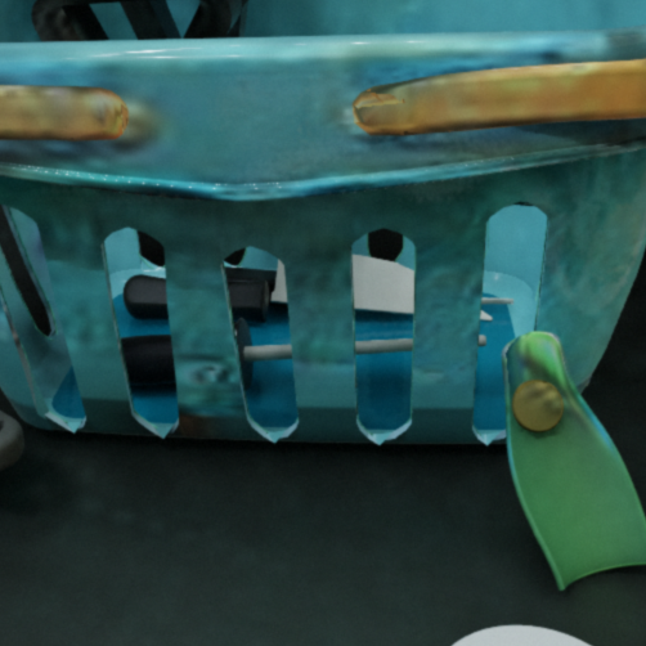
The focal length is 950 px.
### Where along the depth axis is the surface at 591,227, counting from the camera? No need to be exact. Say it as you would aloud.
Nine inches.

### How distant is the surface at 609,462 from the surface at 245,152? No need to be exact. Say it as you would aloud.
Five inches.

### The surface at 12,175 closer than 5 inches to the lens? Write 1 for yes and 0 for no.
0

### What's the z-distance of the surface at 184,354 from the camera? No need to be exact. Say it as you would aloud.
Ten inches.

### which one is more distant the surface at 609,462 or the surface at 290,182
The surface at 609,462.

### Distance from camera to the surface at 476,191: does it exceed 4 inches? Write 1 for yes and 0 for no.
1

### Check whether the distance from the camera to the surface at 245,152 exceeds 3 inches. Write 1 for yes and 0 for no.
1

